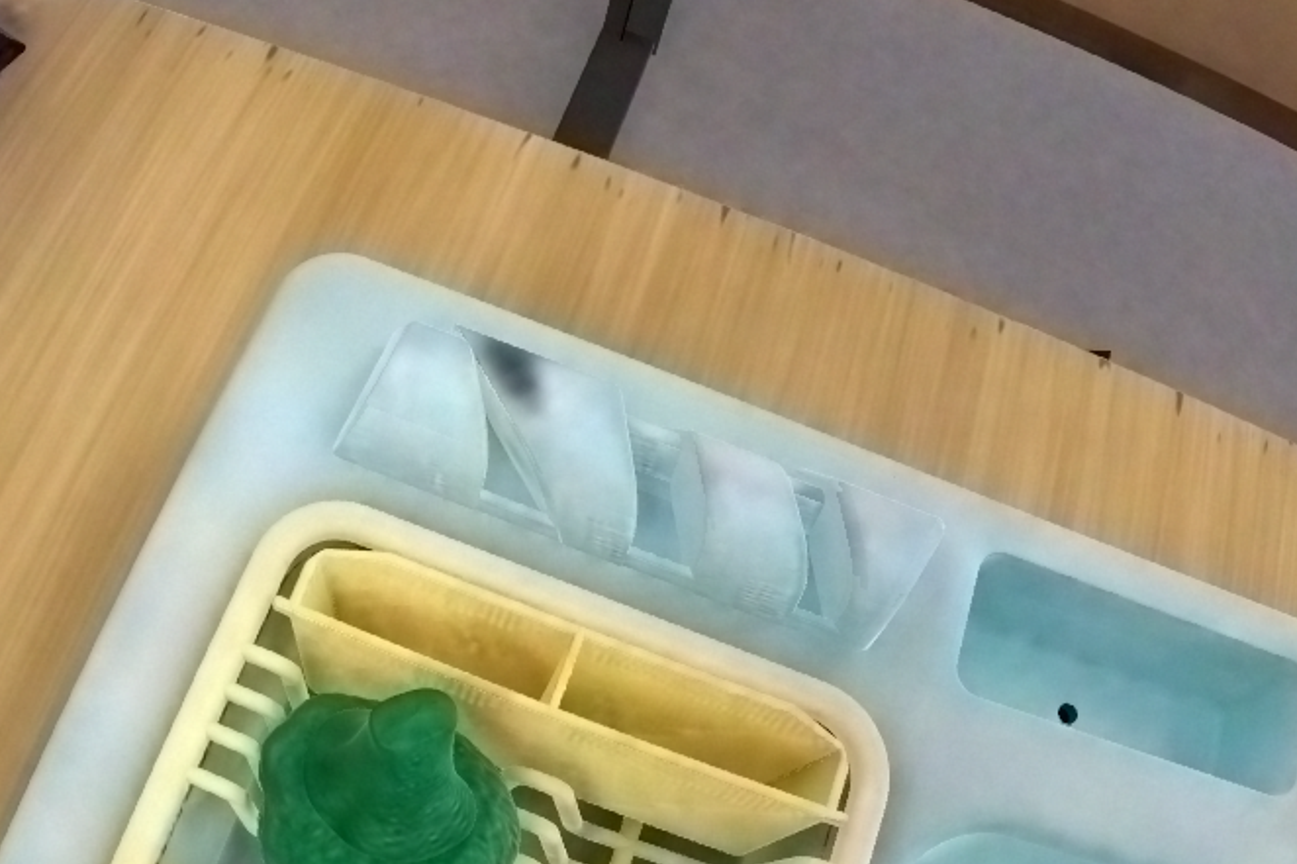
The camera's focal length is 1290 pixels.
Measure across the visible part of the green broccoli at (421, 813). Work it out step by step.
Actual size ≈ 4.8 cm
Opposite edges: (256, 821), (517, 809)
Size in the image = √((517 - 256)² + (821 - 809)²) = 261 px
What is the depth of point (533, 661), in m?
0.258
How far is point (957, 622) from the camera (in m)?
0.259
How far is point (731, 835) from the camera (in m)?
0.255
